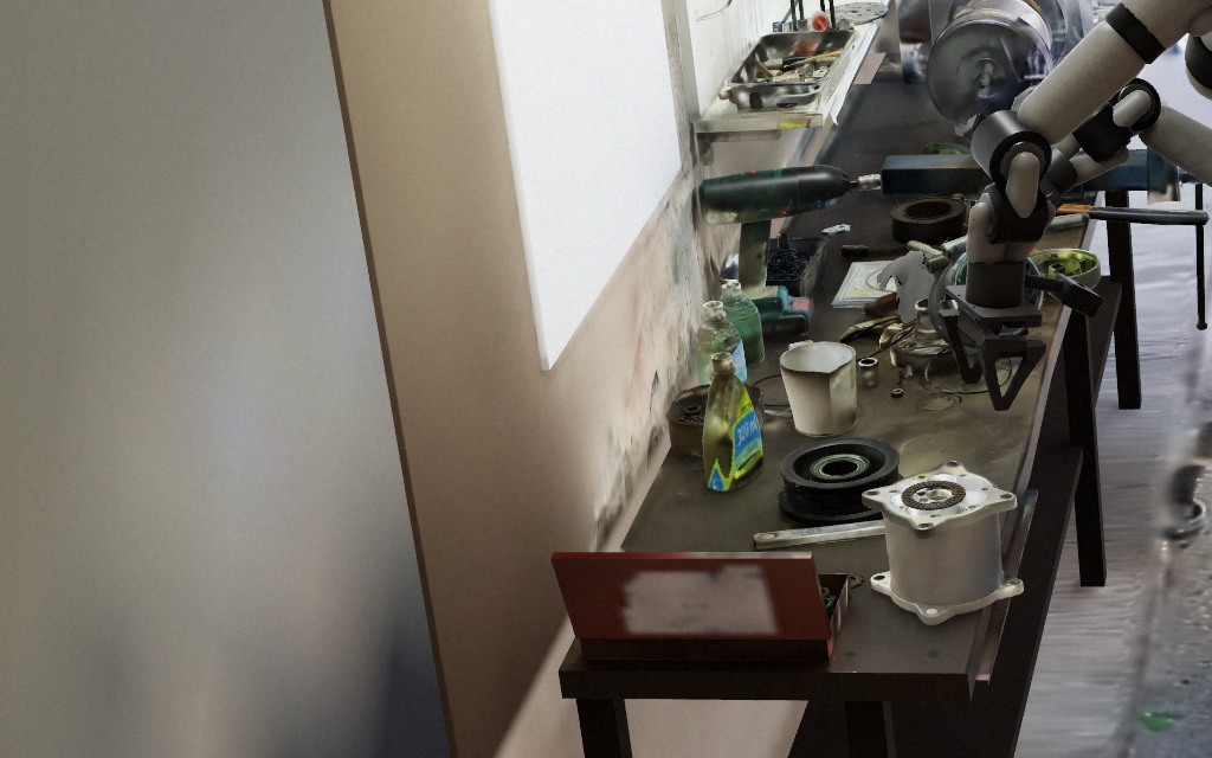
- the red box at pixel 662,610 size along longest axis: 0.3 m
- shallower of the cordless drill at pixel 810,187 and the red box at pixel 662,610: the red box
- camera depth of the white measuring jug at pixel 822,391: 3.4 m
